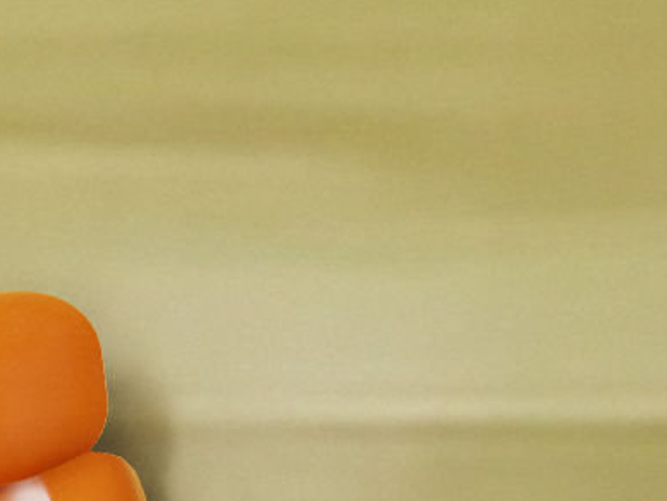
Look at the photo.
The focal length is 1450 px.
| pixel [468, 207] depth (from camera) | 20.3 cm. |
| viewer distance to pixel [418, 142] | 20.7 cm. |
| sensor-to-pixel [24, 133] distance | 21.2 cm. |
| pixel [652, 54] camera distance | 20.9 cm. |
